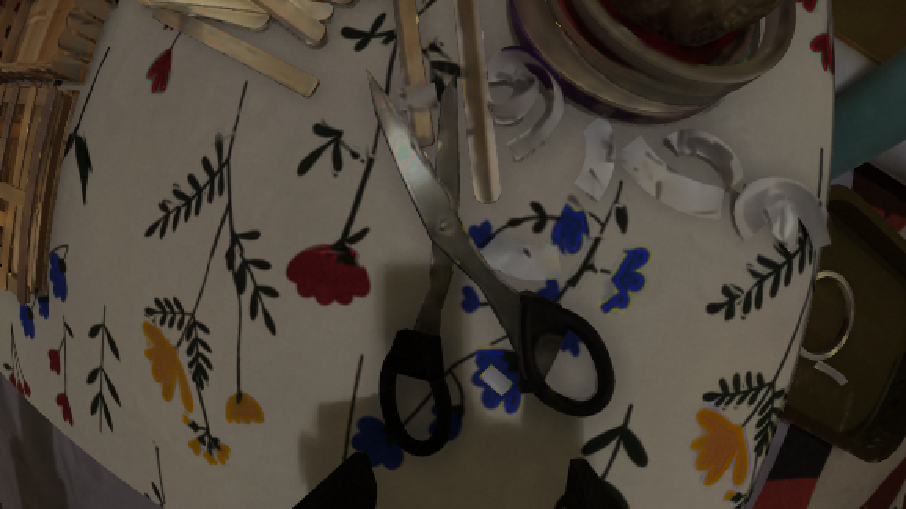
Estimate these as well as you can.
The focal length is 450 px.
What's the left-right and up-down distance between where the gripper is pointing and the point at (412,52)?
24mm to the left and 89mm up

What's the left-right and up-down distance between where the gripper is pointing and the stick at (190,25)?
131mm to the left and 116mm up

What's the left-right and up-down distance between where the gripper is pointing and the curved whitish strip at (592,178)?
38mm to the right and 47mm up

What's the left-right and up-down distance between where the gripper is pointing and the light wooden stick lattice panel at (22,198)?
244mm to the left and 52mm up

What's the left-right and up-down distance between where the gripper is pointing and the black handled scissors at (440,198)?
13mm to the left and 41mm up

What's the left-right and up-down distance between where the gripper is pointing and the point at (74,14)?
204mm to the left and 139mm up

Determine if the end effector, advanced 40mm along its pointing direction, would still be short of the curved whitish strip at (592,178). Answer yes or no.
yes

